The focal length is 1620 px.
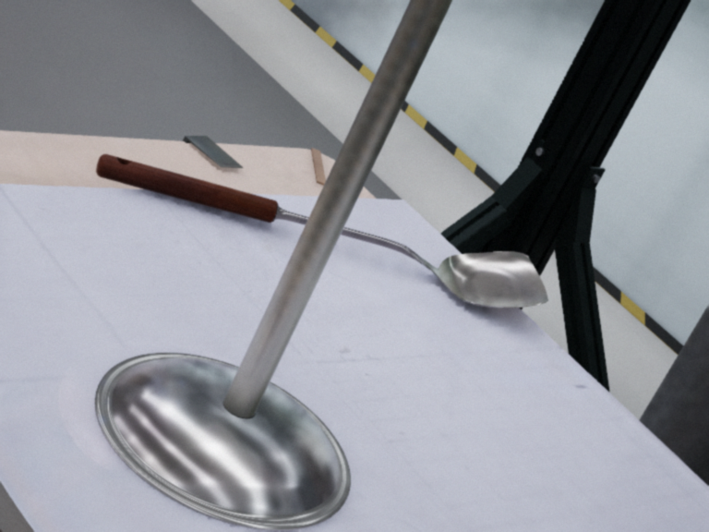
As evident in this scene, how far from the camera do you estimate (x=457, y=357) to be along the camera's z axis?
1.10 metres

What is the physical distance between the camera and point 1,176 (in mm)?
1100

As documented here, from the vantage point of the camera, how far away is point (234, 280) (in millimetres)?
1066

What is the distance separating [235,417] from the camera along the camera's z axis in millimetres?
885

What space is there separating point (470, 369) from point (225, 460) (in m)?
0.28

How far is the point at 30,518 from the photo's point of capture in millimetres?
776

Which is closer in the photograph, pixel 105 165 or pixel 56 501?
pixel 56 501

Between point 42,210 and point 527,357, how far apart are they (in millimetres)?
354

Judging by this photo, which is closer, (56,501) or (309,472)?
(56,501)

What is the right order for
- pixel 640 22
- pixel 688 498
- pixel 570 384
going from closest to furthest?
pixel 688 498 < pixel 570 384 < pixel 640 22

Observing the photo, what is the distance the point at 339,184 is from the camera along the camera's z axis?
0.82 meters

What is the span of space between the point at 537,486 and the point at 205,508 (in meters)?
0.25

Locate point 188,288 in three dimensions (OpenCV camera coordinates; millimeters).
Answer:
(-105, 14, 1032)

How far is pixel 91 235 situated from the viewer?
103.9cm

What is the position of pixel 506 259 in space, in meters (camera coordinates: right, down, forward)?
(0.115, -0.005, 1.234)

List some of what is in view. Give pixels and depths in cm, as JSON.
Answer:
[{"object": "wooden-handled utensil", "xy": [474, 280], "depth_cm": 121.4}, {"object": "silver metal stand", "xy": [208, 423], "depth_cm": 87.1}]

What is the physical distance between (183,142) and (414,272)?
219 mm

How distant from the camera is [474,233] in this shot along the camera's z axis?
8.058ft
